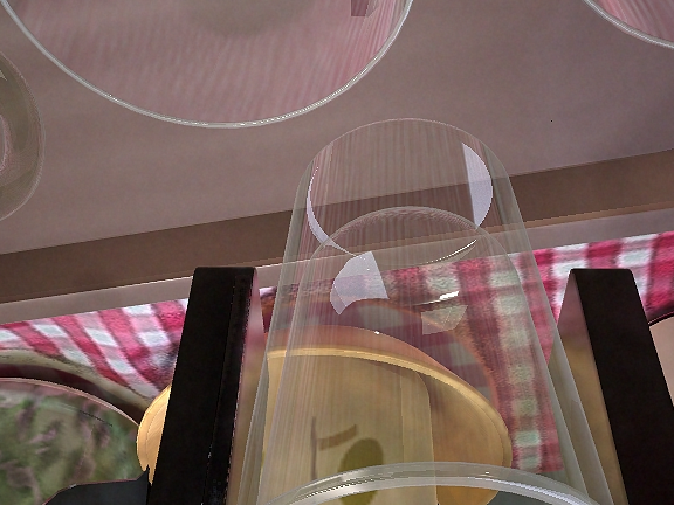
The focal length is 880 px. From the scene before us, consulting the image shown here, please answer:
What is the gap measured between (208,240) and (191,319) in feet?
0.741

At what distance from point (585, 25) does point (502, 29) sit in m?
0.024

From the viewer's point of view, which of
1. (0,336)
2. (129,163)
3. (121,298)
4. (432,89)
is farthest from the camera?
(0,336)

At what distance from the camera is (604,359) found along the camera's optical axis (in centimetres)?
8.9

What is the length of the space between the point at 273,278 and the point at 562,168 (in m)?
0.108

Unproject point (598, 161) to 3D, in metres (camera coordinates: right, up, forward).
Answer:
(0.087, 0.030, 0.291)

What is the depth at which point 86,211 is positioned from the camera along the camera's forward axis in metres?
0.316

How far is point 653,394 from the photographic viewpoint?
86 mm

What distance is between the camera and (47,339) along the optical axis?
14.92 inches

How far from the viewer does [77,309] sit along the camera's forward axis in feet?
1.092

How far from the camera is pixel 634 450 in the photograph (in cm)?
8.2

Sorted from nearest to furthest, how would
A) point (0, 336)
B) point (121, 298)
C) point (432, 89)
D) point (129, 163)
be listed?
point (432, 89)
point (129, 163)
point (121, 298)
point (0, 336)

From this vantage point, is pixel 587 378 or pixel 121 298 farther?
pixel 121 298

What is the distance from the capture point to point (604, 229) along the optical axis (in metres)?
0.295

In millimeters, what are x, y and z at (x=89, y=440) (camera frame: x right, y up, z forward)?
(-105, -80, 377)

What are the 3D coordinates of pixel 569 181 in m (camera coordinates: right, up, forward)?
(0.078, 0.024, 0.294)

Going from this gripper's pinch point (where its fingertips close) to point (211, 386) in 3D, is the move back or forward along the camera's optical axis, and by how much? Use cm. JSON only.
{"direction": "back", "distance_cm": 2.0}

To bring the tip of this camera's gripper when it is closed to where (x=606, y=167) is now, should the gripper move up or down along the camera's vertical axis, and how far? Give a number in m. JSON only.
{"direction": "up", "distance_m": 0.036}

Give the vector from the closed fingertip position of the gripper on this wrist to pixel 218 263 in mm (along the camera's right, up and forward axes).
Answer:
(-52, 4, 209)

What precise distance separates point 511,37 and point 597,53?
0.027 metres

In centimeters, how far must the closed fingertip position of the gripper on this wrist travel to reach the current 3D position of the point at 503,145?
19.1

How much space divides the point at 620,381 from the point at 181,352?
0.044 meters

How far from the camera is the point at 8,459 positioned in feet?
1.173

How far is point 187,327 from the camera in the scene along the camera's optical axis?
0.093 meters

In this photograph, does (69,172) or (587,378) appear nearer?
(587,378)

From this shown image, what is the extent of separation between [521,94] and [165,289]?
14.4 centimetres
